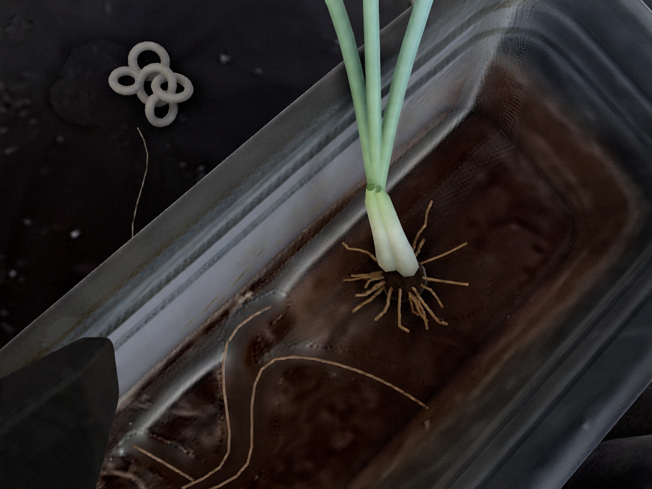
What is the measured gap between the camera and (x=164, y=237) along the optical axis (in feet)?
0.735

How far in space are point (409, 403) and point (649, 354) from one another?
0.104 m

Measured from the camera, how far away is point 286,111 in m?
0.240

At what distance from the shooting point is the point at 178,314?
26.6 centimetres

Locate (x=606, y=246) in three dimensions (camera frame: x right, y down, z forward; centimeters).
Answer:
(11.8, 0.1, 32.0)

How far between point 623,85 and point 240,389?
18.9 centimetres

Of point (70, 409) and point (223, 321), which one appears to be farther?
point (223, 321)

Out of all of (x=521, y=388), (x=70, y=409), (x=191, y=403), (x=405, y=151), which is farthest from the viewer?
(x=405, y=151)

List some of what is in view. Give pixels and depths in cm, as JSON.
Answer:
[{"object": "green onion seedling", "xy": [400, 265], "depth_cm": 29.0}]

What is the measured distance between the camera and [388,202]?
25.0 centimetres

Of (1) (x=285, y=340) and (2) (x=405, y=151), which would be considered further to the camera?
(2) (x=405, y=151)

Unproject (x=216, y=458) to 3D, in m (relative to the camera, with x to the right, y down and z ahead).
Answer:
(-0.043, 0.084, 0.298)

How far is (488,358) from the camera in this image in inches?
12.31

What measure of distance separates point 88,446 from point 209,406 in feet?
0.677

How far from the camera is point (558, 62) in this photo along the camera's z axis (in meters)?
0.298

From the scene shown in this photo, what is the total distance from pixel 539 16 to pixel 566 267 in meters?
0.110

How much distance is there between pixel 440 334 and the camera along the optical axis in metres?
0.325

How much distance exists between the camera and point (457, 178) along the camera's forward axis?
1.106 ft
